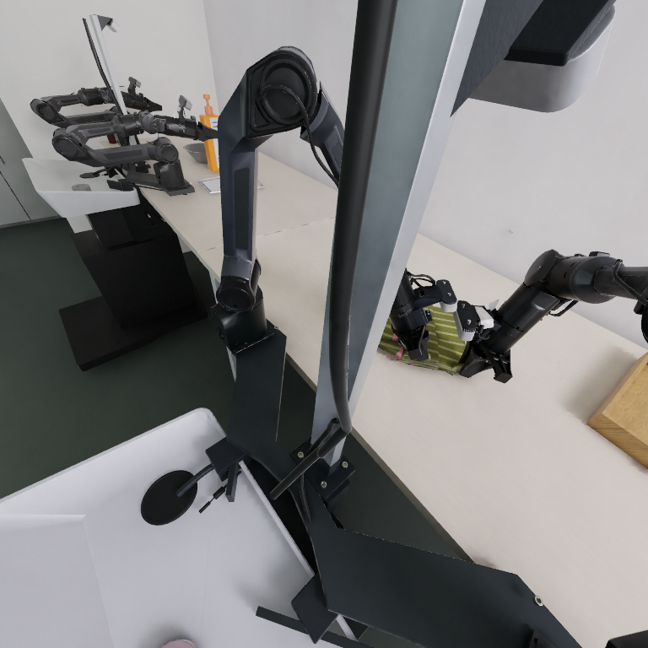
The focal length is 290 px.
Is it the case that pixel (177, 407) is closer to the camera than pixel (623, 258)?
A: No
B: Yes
A
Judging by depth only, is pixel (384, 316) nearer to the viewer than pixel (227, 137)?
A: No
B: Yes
B
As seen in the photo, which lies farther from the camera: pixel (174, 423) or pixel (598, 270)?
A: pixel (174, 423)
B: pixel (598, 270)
A
